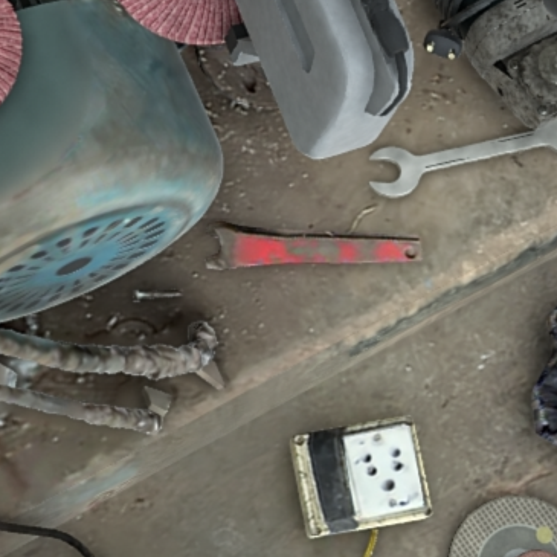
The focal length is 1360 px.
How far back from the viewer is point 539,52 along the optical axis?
96.0 centimetres

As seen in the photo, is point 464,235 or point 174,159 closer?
point 174,159

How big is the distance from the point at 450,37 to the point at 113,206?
311 millimetres

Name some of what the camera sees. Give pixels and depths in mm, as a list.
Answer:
- socket box [363,490]: 957 mm

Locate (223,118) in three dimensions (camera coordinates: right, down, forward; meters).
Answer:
(-0.041, -0.119, 1.007)

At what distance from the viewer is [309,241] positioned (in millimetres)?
986

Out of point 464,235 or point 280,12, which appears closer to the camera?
point 280,12

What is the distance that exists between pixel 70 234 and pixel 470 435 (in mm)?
375

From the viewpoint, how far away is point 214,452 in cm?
99.4

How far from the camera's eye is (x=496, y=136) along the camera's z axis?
101.4cm

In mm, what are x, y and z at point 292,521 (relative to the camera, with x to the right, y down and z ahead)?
(10, 177, 990)

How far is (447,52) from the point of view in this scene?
0.963 m

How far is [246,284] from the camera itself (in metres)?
0.980

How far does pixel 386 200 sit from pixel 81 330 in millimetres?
241

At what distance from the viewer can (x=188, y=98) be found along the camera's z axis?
2.716 ft

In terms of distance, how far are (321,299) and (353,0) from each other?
445mm

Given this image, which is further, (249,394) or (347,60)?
(249,394)

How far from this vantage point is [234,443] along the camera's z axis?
0.997m
